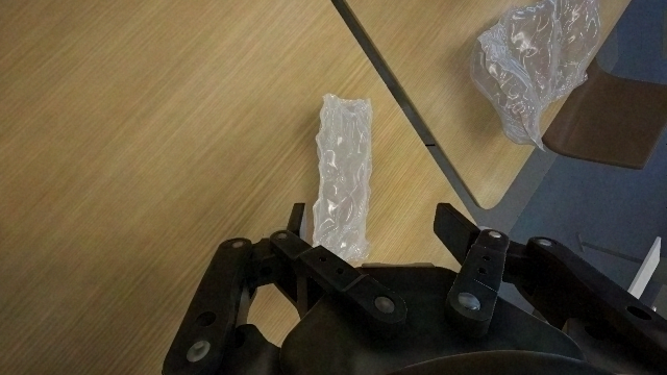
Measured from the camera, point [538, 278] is 11 cm away.
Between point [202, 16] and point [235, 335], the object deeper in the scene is point [202, 16].
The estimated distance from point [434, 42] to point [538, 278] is 30 cm.
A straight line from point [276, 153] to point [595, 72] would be 153 cm long.
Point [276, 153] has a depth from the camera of 24 cm.
